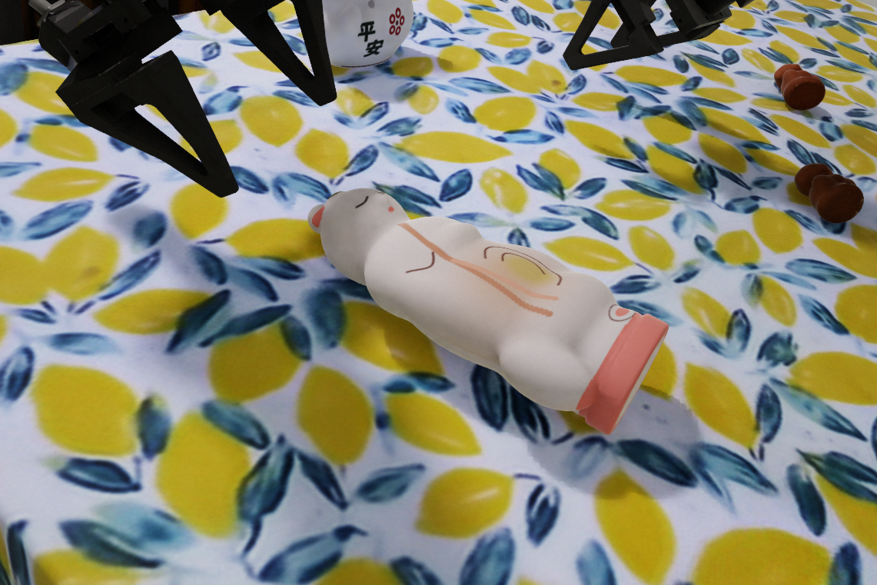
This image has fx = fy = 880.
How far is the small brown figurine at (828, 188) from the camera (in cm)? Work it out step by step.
Actual size ≈ 5.7 cm
Endpoints: (807, 164), (853, 217)
Size in pixels = √((853 − 807)² + (217 − 164)²) = 70 px
Distance from the camera = focal length × actual size / size in pixels = 880 × 5.7 / 70 = 71.7 cm
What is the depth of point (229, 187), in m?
0.438
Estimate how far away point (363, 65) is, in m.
0.741
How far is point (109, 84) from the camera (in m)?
0.396
